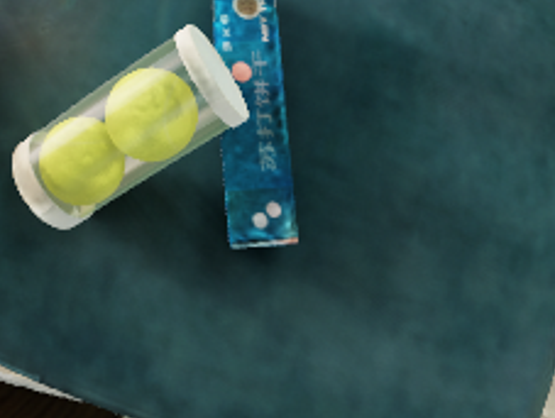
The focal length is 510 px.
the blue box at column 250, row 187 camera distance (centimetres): 36
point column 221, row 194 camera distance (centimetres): 40
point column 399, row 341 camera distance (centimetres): 41
